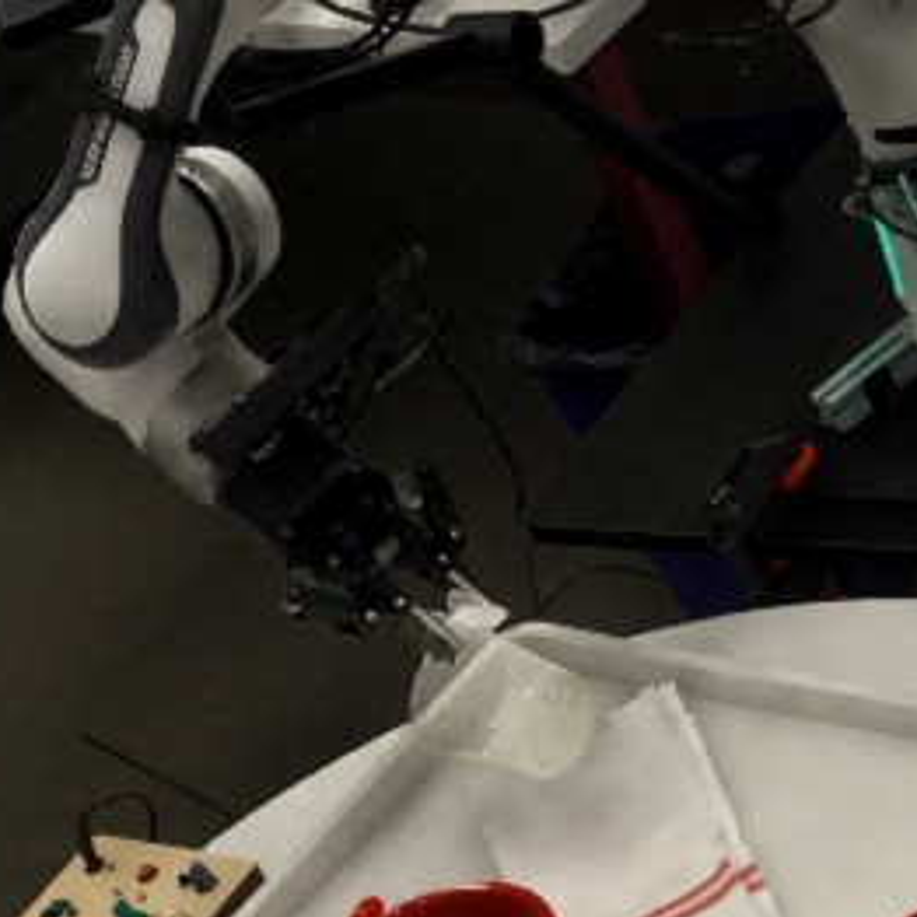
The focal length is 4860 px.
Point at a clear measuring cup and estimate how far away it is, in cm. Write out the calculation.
Location: (526, 715)
Edge pixels: (420, 666), (590, 710)
Apparent size = √((590 - 420)² + (710 - 666)²) = 176 px
Physical size ≈ 10.4 cm
Depth = focal length · physical size / apparent size = 4860 · 10.4 / 176 = 287.2 cm
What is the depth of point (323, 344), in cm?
281.2
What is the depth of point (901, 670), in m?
2.940
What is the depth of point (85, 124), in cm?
272.7
